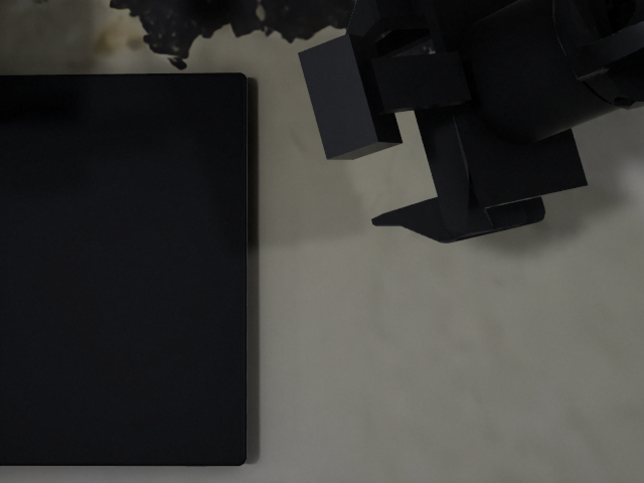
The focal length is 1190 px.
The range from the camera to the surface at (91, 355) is 63.0 cm.
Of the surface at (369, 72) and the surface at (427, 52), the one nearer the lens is the surface at (369, 72).
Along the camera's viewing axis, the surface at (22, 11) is 66.3 cm out.
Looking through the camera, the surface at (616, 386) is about 63.8 cm away.
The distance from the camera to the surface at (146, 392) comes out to 62.8 cm.
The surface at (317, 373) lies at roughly 64.5 cm from the camera.
